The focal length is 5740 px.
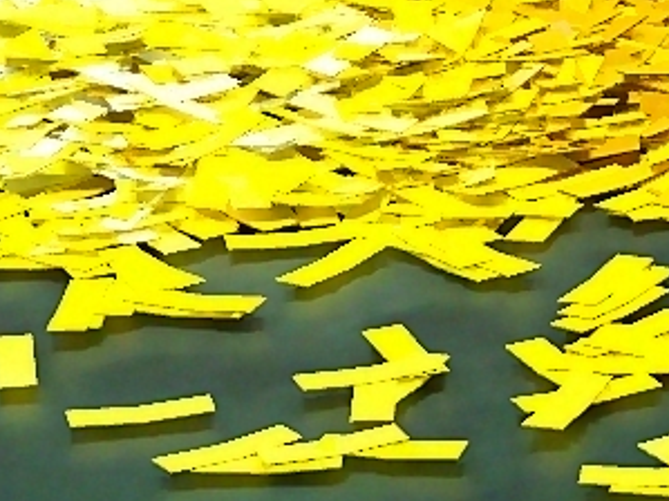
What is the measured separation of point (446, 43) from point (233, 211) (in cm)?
4.2

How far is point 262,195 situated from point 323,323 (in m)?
0.031

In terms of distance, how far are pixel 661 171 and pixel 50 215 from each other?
6.5cm

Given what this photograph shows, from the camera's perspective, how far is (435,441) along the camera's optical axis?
0.539m

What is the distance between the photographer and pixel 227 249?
59.8cm

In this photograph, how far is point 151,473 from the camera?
0.540 metres

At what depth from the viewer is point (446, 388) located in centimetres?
55.7

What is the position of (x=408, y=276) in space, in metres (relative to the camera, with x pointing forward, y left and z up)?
(0.587, -0.008, -0.003)

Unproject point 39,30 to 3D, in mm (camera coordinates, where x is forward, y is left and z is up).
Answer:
(647, 33, 25)

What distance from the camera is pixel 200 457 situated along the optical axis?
538mm

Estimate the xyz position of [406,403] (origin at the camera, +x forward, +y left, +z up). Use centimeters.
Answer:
(55.3, -0.7, -1.5)

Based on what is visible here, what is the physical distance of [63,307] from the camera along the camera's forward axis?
0.579 metres

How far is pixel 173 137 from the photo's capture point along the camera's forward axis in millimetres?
617

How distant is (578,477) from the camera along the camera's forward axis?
20.99 inches

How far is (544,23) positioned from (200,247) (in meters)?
0.064

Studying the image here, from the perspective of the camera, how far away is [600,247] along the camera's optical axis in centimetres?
59.2
